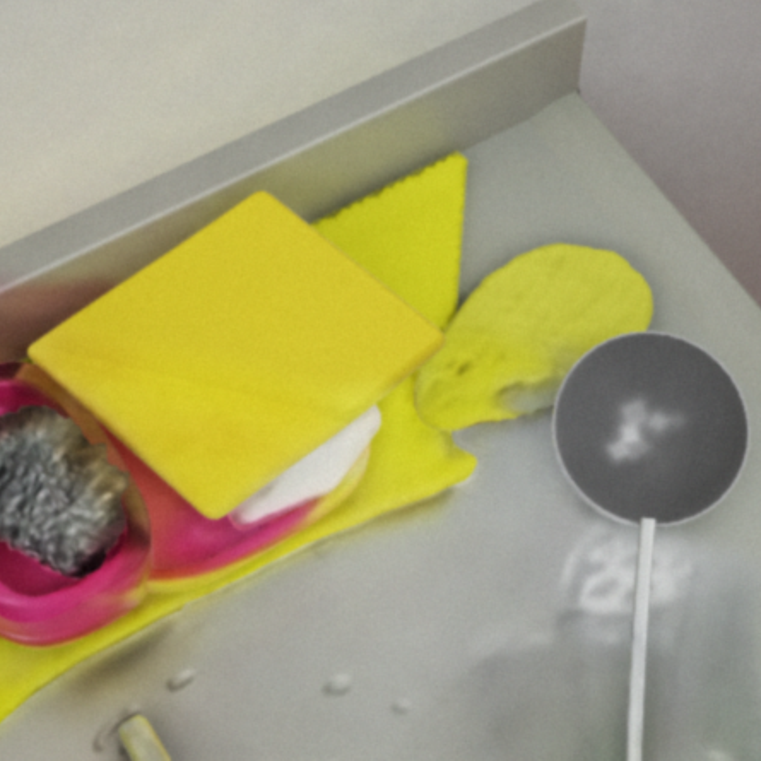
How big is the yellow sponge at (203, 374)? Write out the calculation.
Physical size ≈ 12.5 cm
Edge pixels: (118, 439), (354, 261)
Size in the image = √((354 − 118)² + (439 − 261)²) = 296 px
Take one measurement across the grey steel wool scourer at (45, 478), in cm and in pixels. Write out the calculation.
Physical size ≈ 5.7 cm
Edge pixels: (4, 541), (79, 426)
Size in the image = √((79 − 4)² + (541 − 426)²) = 137 px
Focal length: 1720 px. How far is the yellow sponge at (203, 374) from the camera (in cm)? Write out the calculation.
Distance from the camera = focal length × physical size ÷ size in the image = 1720 × 12.5 ÷ 296 = 72.6 cm
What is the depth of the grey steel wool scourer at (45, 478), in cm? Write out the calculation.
Distance from the camera = focal length × physical size ÷ size in the image = 1720 × 5.7 ÷ 137 = 71.6 cm
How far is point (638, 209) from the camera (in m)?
0.853
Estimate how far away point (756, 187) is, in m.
1.204
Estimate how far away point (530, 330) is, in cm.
79.8
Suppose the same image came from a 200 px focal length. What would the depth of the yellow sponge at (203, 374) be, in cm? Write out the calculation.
Distance from the camera = focal length × physical size ÷ size in the image = 200 × 12.5 ÷ 296 = 8.4 cm
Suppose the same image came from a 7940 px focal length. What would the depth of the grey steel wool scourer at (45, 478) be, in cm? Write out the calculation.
Distance from the camera = focal length × physical size ÷ size in the image = 7940 × 5.7 ÷ 137 = 330.4 cm
